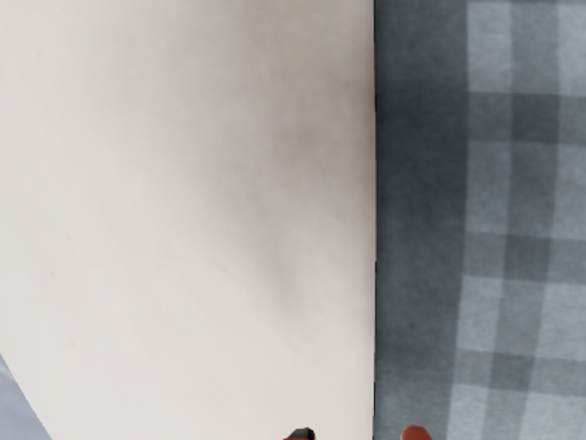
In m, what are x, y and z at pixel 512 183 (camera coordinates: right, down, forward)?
(0.061, -0.010, 0.122)

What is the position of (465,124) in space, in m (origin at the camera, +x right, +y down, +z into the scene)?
(0.048, -0.027, 0.125)

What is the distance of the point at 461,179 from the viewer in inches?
5.08

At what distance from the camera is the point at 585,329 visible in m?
0.121

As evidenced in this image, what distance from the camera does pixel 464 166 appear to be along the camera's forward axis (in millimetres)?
128

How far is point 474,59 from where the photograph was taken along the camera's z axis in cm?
11.9

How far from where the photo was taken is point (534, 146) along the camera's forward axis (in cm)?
11.7

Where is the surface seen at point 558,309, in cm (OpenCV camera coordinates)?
(7.8, 2.7, 12.4)

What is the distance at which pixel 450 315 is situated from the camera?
0.140 metres

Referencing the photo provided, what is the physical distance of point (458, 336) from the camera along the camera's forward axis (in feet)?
0.461

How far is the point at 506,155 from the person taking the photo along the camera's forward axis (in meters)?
0.121

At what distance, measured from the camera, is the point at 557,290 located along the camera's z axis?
0.402ft
